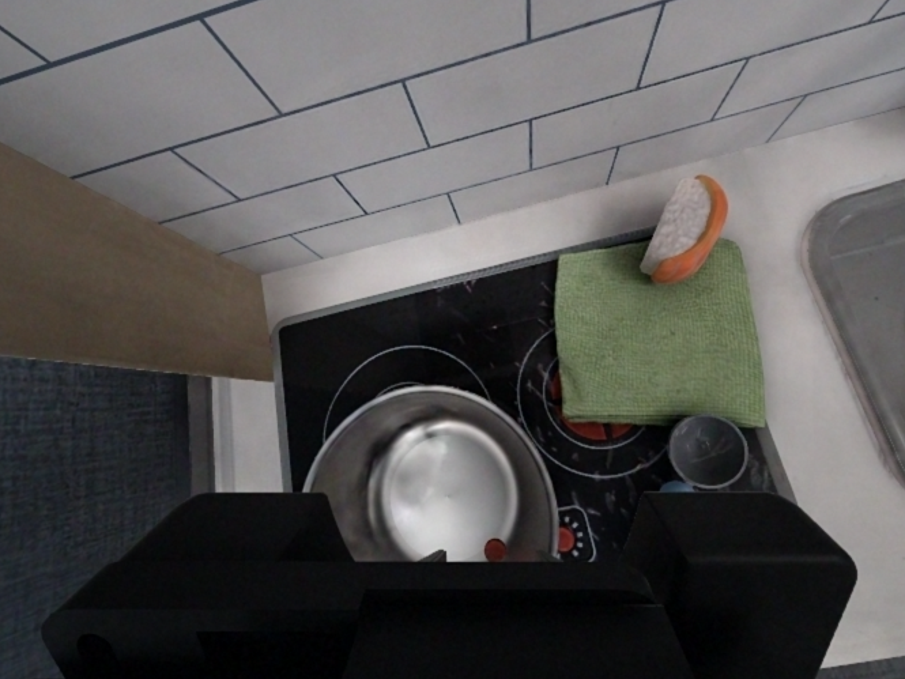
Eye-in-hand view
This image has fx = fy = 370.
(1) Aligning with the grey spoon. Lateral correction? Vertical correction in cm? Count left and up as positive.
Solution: (-11.8, 1.4)
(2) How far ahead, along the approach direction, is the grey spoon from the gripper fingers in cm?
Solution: 5.8
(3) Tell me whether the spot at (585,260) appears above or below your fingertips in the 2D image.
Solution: above
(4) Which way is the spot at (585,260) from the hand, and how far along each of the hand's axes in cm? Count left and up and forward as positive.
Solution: (-5.7, 10.1, 11.7)
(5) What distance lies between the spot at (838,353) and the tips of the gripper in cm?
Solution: 21.6
